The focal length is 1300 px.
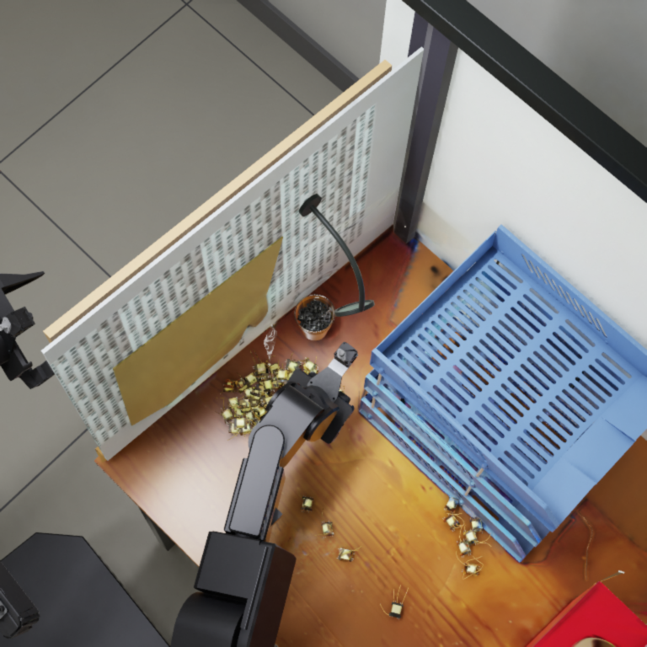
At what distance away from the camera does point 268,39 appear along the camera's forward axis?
3.062 metres

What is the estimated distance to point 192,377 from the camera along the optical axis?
1937 mm

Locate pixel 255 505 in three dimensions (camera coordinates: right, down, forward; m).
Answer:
(-0.089, 0.239, 1.708)

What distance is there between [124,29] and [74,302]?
0.688m

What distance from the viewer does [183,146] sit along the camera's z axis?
296.5cm

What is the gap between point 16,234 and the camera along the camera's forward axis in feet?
9.465

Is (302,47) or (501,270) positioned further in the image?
(302,47)

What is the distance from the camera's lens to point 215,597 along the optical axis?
1.695 metres

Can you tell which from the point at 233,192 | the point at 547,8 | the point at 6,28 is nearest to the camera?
the point at 233,192

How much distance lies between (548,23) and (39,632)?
1.404 m

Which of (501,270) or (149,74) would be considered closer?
(501,270)

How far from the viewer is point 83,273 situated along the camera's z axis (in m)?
2.857

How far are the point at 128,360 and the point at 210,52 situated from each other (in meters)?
1.527

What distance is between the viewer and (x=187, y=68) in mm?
3032

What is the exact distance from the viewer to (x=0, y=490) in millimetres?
2694

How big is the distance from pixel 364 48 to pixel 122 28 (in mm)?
629

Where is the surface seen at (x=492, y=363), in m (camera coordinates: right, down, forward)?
(0.263, 0.062, 2.024)

